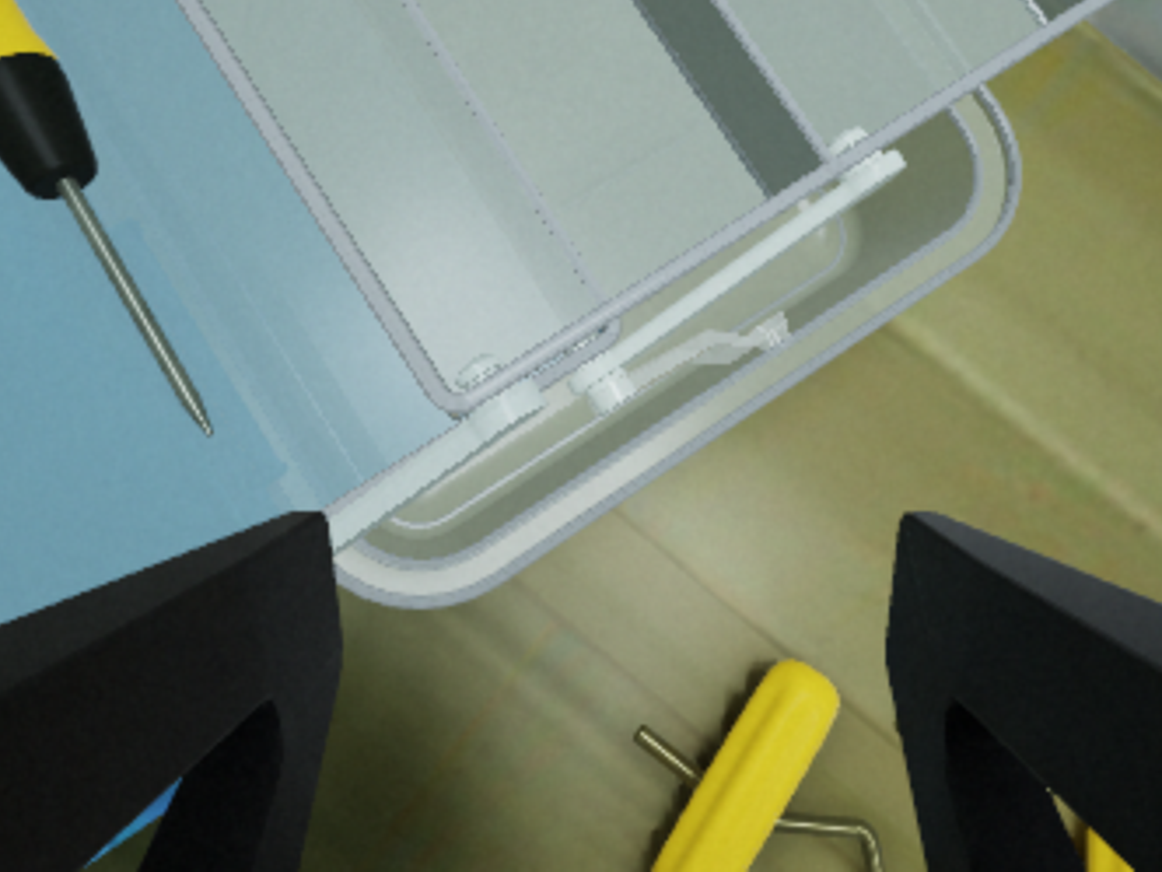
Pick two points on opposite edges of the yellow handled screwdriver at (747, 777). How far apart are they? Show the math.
Real size ≈ 1.7 cm
Endpoints: (714, 758), (787, 801)
Size in the image = √((787 - 714)² + (801 - 758)²) = 85 px
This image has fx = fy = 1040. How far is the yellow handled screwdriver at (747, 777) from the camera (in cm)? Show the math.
Depth = focal length × real size / size in the image = 1040 × 1.7 / 85 = 20.8 cm
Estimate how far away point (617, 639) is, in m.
0.243
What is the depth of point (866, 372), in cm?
26.8
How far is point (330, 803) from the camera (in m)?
0.225
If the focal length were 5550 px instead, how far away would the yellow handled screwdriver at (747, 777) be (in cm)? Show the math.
Depth = focal length × real size / size in the image = 5550 × 1.7 / 85 = 111.0 cm
